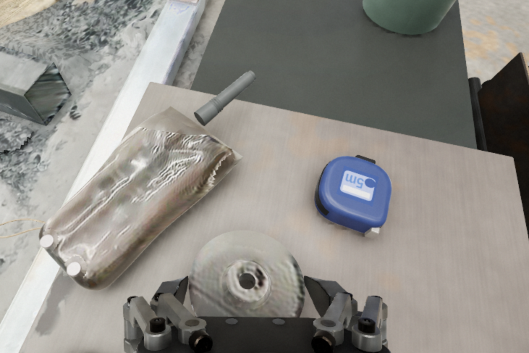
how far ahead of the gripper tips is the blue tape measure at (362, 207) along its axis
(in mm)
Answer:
Something like 28 mm.
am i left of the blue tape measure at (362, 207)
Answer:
Yep
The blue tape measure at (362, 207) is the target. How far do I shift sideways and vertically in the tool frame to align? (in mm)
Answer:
It's 98 mm right and 50 mm up.
